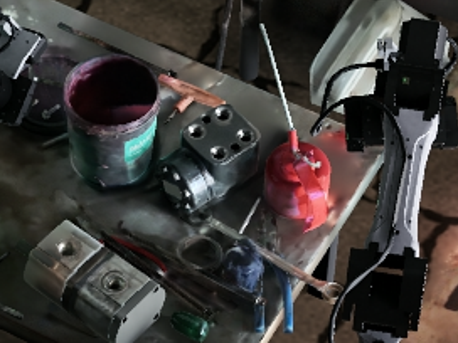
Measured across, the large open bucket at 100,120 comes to 0.12 metres.
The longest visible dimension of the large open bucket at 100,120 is 0.18 metres.
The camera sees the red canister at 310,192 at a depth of 4.13 metres.
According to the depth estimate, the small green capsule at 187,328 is 4.08 metres from the camera.
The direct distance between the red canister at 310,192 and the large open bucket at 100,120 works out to 0.33 metres.
